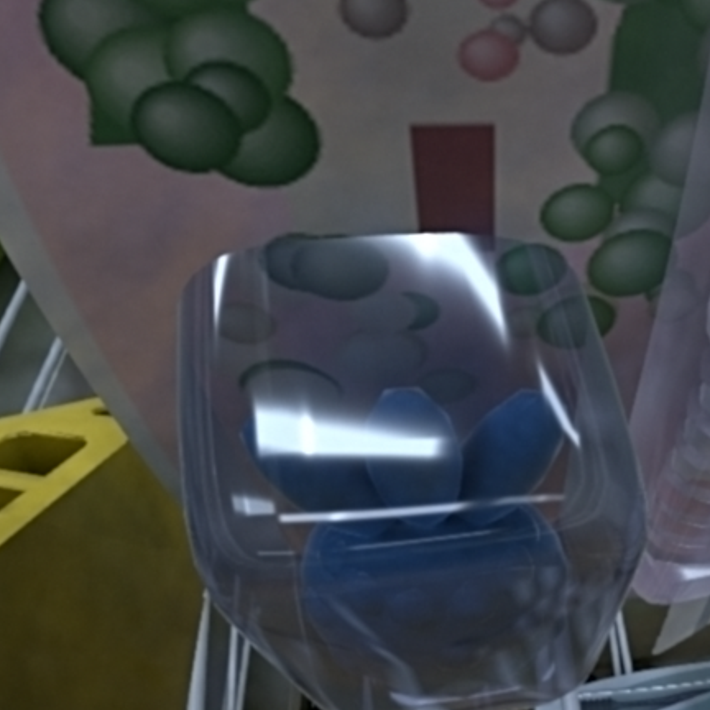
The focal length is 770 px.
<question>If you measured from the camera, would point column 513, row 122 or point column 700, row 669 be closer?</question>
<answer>point column 513, row 122</answer>
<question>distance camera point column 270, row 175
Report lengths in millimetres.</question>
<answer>50</answer>
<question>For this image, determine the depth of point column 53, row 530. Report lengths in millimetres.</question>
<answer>69</answer>
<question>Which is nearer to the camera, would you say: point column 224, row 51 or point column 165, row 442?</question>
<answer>point column 224, row 51</answer>
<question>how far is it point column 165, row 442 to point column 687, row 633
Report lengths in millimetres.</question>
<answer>424</answer>
